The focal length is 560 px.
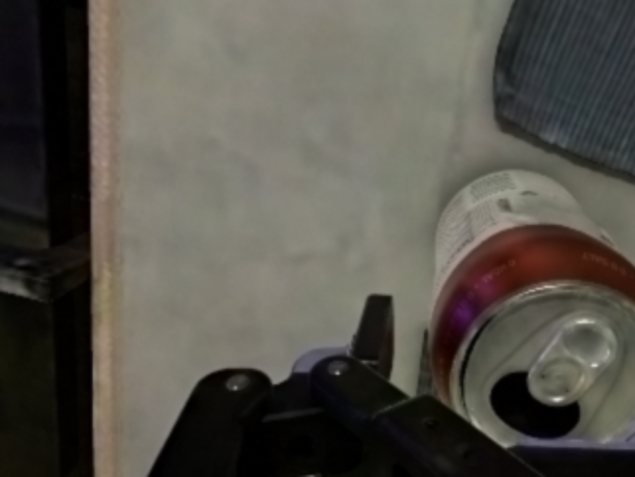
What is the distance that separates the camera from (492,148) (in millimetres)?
229

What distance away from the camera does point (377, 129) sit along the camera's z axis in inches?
9.40

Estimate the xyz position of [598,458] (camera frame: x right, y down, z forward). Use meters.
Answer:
(0.047, 0.037, 0.084)

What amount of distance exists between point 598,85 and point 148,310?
0.742 ft

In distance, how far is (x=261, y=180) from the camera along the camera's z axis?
258 mm

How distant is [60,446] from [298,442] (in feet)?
0.950

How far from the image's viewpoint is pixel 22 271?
0.904 ft

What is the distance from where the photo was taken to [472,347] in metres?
0.131

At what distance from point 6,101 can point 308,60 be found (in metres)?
0.145

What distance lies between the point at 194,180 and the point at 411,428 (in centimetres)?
19.7

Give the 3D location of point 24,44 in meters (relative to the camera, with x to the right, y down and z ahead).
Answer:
(-0.119, -0.083, 0.287)

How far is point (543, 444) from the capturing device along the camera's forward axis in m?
0.090

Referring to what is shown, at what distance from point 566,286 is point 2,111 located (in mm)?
272

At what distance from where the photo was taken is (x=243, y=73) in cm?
24.6

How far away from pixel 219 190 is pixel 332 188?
0.161 ft

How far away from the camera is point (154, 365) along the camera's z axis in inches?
11.79

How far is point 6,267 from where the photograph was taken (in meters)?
0.277

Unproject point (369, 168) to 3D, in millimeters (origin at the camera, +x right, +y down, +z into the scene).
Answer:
(26, -29, 245)
